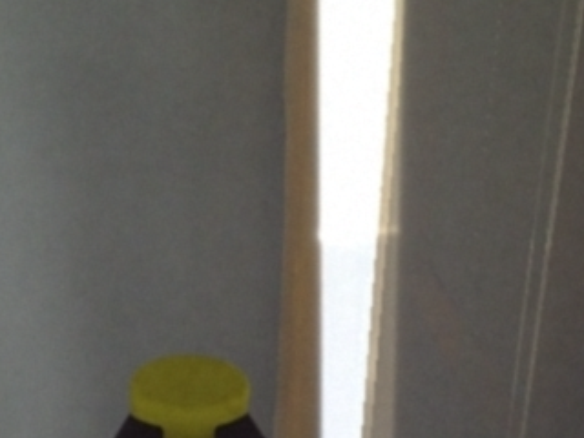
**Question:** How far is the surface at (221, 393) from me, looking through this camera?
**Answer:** 4 inches.

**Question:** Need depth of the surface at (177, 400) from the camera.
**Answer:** 4 inches.

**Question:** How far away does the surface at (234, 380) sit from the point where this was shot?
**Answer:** 4 inches.

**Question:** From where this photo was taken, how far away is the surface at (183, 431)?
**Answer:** 4 inches.

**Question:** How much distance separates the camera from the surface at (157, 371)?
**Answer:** 4 inches.

